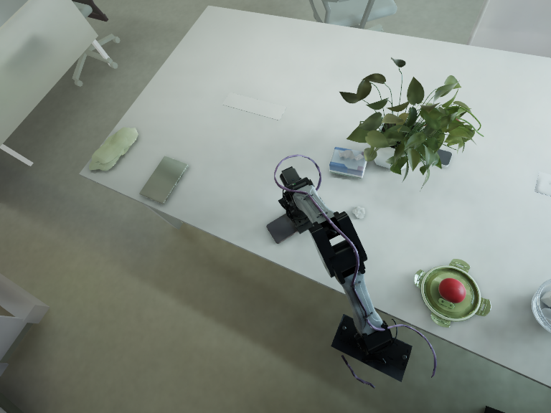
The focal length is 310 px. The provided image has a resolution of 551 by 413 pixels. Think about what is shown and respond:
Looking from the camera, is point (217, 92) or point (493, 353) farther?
point (217, 92)

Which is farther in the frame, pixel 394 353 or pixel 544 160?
pixel 544 160

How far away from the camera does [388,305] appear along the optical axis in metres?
0.97

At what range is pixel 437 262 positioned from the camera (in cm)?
99.4

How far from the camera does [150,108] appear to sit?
4.944ft

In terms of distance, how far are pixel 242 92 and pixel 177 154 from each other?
0.42 meters

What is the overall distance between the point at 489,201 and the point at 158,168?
125.1 cm

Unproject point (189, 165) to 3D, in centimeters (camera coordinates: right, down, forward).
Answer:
(-36.5, -17.4, 132.6)

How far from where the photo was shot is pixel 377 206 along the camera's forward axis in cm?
110.5

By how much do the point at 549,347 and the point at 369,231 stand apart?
564 millimetres

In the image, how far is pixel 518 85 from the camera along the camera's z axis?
120.6 cm

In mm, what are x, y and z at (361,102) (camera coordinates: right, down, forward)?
(355, -430, 1303)

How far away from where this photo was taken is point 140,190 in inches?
51.83

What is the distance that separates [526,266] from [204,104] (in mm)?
1363

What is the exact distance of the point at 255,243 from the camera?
3.702 feet

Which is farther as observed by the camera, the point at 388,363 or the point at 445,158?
the point at 445,158

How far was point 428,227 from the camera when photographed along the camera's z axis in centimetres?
104.4
